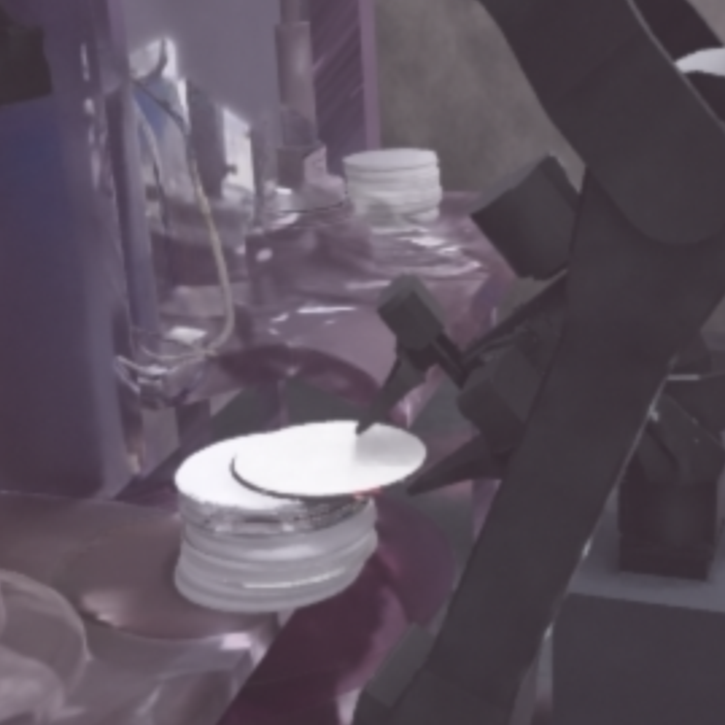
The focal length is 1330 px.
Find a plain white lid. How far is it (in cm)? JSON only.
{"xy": [284, 459], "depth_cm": 95.2}
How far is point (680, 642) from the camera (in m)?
0.91
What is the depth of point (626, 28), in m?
0.36
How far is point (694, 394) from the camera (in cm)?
87.5
